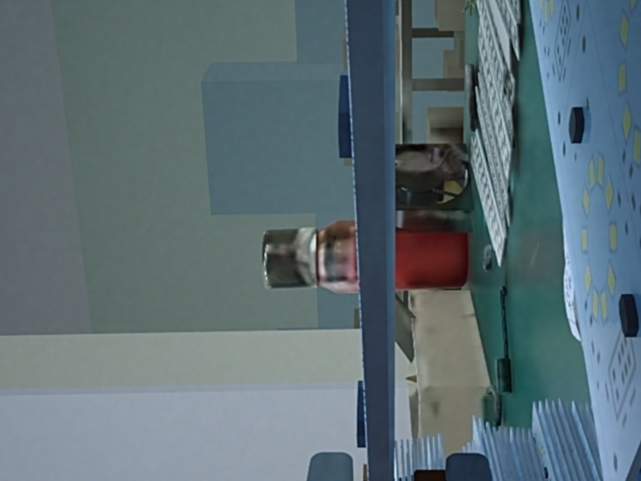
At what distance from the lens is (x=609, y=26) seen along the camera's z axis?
134 mm

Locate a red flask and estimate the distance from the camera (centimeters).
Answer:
(317, 257), 129.7 centimeters

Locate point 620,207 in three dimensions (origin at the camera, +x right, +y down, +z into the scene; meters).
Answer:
(0.036, -0.004, 0.130)

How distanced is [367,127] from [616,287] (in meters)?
0.098

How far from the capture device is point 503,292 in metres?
0.918

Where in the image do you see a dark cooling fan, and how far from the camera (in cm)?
[426,192], 123.0 cm

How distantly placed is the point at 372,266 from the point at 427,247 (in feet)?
4.063

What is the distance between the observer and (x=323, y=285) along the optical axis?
51.87 inches

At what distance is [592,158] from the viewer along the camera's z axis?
14.6 cm

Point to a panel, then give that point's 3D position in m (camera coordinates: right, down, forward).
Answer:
(372,168), at (0.002, -0.003, 0.044)

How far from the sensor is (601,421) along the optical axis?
14.4 cm

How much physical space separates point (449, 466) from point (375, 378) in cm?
4.8

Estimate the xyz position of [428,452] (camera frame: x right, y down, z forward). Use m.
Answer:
(0.053, 0.104, 0.535)

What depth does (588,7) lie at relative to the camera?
5.78 inches

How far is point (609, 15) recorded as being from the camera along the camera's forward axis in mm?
133

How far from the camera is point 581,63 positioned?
15.3 cm

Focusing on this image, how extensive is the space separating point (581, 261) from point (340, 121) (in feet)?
0.346

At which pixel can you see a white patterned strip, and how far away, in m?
(486,177), 1.036 m
